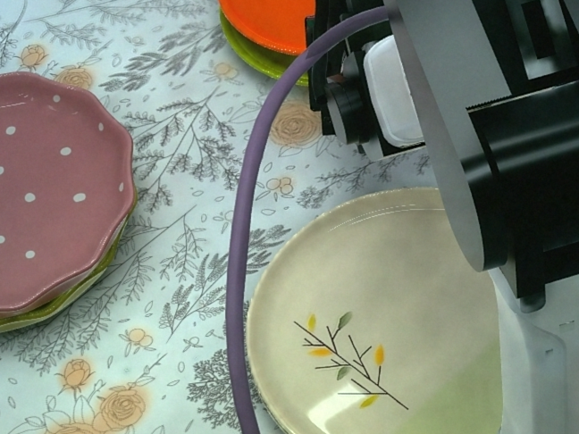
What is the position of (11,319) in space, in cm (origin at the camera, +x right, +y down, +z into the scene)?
(-17.2, 6.3, 113.6)

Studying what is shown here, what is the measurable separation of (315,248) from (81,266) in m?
0.148

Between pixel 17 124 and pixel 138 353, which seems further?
pixel 17 124

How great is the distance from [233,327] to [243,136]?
0.549 m

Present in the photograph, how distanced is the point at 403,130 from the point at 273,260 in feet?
0.848

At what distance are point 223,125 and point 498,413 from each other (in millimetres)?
296

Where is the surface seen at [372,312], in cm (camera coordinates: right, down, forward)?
(5.1, 5.9, 112.9)

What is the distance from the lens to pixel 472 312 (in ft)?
3.683

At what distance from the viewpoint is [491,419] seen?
42.42 inches

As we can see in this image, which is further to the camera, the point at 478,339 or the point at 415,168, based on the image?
the point at 415,168

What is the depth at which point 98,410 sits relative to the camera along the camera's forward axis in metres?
1.123

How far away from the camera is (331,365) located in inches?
43.61

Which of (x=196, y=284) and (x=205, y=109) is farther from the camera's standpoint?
(x=205, y=109)

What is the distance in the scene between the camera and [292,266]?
3.791 ft

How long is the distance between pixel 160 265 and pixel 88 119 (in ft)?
0.375

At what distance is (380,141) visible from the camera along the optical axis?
939 millimetres

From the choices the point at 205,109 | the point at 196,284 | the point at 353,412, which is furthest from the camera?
the point at 205,109

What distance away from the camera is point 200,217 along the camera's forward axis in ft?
3.946

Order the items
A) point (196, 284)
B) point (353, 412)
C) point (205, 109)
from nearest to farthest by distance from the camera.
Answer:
1. point (353, 412)
2. point (196, 284)
3. point (205, 109)

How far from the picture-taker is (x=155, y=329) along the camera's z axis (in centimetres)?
115.4

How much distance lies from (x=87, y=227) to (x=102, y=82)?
5.81 inches

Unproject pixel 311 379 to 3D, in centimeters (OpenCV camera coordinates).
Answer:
(1.3, 9.8, 110.4)

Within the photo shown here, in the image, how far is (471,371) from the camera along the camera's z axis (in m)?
1.098
